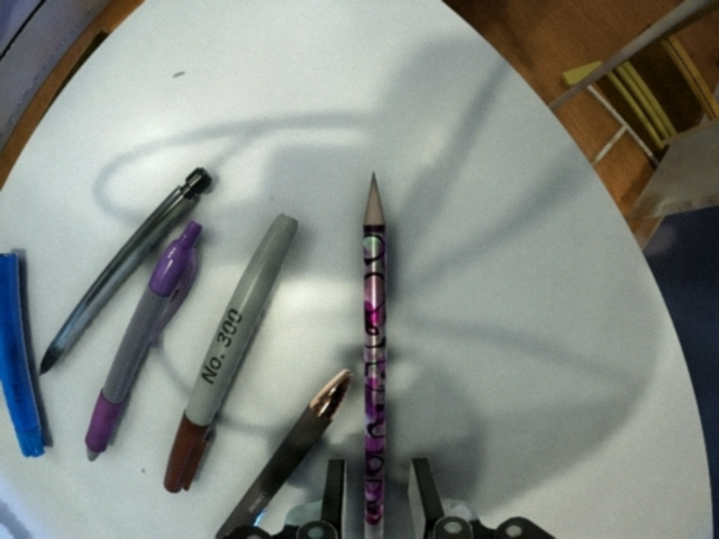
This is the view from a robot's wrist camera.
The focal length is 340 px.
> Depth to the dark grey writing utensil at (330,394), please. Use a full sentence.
The distance from the camera to the dark grey writing utensil at (330,394) comes out to 11.3cm.
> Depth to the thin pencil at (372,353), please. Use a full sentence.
The distance from the camera to the thin pencil at (372,353) comes out to 11.4cm.
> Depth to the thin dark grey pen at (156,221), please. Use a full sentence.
The distance from the camera to the thin dark grey pen at (156,221) comes out to 10.8cm.
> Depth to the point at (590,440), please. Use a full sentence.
The distance from the camera to the point at (590,440) comes out to 12.7cm.
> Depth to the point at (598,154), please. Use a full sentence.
The distance from the camera to the point at (598,154) comes out to 82.4cm.
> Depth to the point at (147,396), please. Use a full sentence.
The distance from the camera to the point at (147,396) comes out to 12.3cm.
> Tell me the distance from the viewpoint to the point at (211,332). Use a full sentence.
The distance from the camera to the point at (211,332) is 12.1cm.
